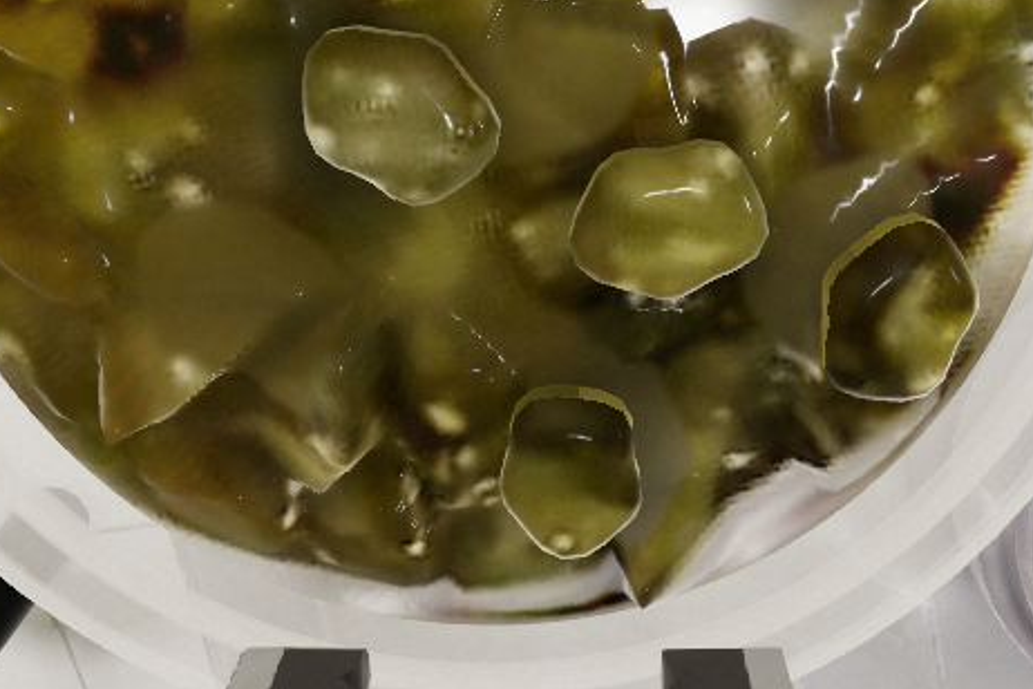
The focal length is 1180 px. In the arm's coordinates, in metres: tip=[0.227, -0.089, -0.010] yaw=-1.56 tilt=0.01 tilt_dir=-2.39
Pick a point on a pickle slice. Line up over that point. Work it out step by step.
Pickle slice: at (582, 506)
Spot straight below the gripper: (528, 510)
Error right in the image ~ 0.008 m
Error up in the image ~ 0.001 m
Image right, in the arm's axes = (cos(yaw), sin(yaw)) = (cos(-1.56), sin(-1.56)) = (0.011, -1.000)
Image up, in the arm's axes = (-sin(yaw), cos(yaw)) = (1.000, 0.011)
Move = error right * image right + error up * image up = 0.008 * (0.011, -1.000) + 0.001 * (1.000, 0.011) = (0.001, -0.008) m
New position = tip + move = (0.227, -0.089) + (0.001, -0.008) = (0.228, -0.097) m
Length of the move = sqrt(0.001**2 + (-0.008)**2) = 0.008 m
Lined up to begin with (within 0.02 m)? 0.008 < 0.02, so yes
